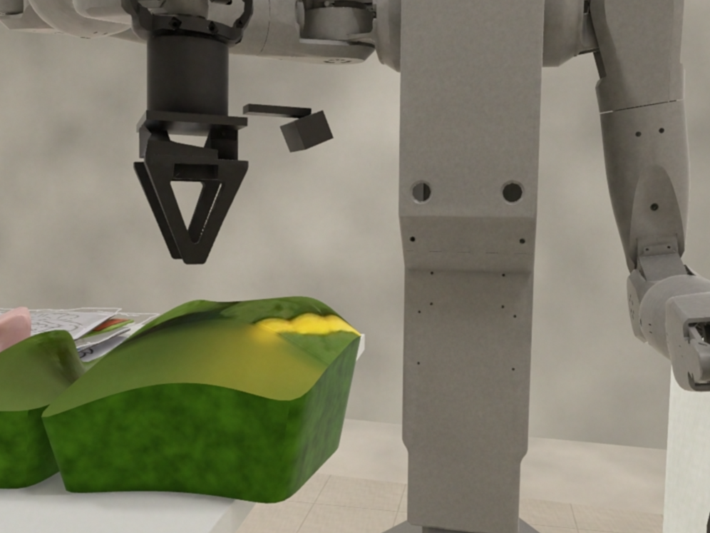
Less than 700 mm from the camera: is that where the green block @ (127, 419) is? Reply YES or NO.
YES

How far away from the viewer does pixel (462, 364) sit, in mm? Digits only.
979

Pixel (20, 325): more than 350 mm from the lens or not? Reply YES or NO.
YES

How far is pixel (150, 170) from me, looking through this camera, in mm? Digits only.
439

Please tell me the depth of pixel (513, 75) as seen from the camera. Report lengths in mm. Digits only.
871

